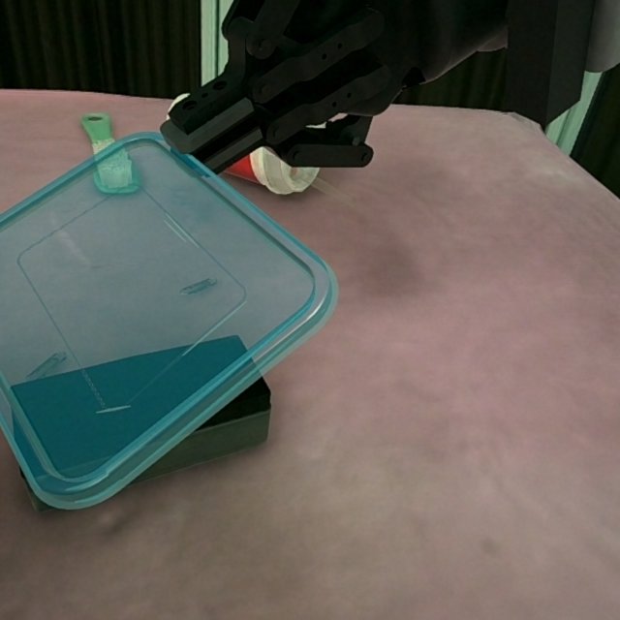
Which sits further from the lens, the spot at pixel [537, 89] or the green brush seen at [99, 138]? green brush seen at [99, 138]
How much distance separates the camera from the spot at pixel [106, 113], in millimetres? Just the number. 623
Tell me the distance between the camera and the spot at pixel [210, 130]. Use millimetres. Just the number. 262
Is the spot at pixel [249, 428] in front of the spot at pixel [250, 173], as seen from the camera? Yes
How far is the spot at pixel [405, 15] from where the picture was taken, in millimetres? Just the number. 288
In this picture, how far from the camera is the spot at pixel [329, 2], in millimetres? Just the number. 264
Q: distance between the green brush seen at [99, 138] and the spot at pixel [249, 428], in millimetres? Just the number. 389
